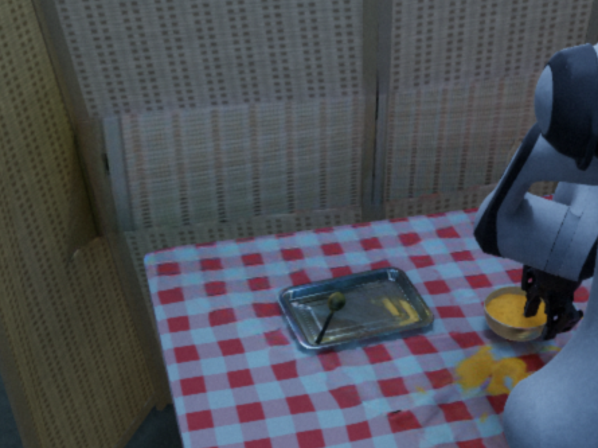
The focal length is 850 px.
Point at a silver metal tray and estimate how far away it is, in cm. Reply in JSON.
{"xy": [370, 299], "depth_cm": 160.6}
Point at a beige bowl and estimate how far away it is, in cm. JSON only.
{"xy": [504, 328], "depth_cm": 144.5}
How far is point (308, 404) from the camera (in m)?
1.401
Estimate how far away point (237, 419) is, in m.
1.386
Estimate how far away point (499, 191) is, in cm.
111.7
